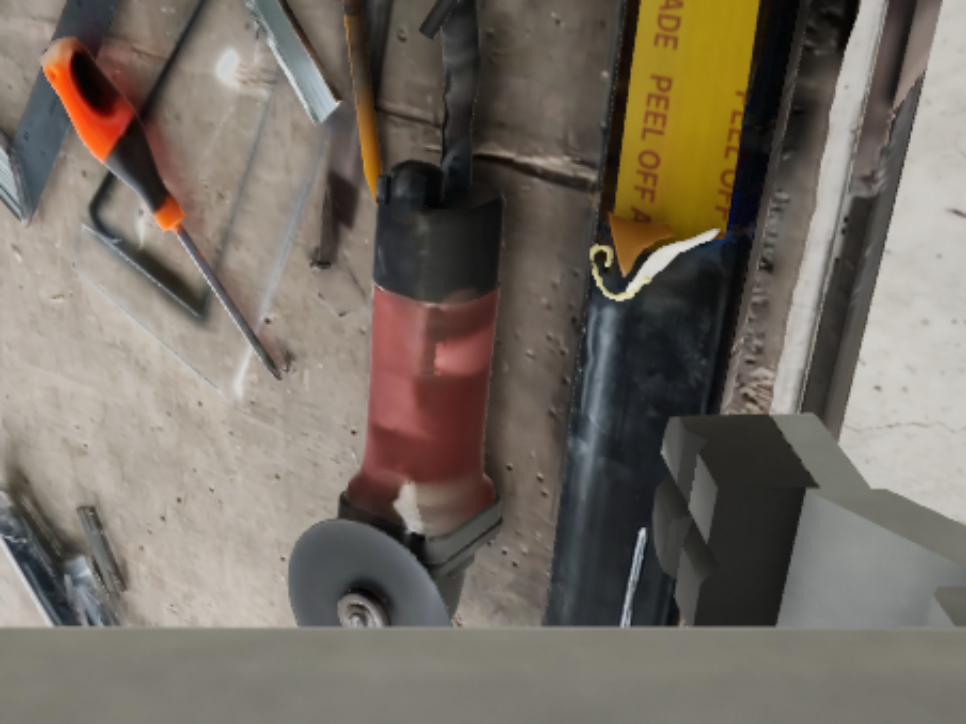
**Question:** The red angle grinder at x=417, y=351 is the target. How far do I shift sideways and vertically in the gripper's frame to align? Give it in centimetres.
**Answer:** right: 5.2 cm, then down: 17.5 cm

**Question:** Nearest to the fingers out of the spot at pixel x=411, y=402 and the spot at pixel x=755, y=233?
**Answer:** the spot at pixel x=755, y=233

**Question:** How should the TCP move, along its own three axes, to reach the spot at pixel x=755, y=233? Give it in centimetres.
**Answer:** right: 16.9 cm, then down: 9.7 cm, then forward: 32.5 cm

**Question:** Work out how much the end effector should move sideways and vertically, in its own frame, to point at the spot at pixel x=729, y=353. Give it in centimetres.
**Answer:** right: 16.7 cm, then down: 14.7 cm

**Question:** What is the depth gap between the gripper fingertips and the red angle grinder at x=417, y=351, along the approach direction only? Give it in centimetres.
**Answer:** 38.5 cm

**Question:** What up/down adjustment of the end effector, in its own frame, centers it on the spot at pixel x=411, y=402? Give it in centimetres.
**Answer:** down: 20.1 cm

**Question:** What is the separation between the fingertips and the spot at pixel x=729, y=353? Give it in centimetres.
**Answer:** 39.4 cm

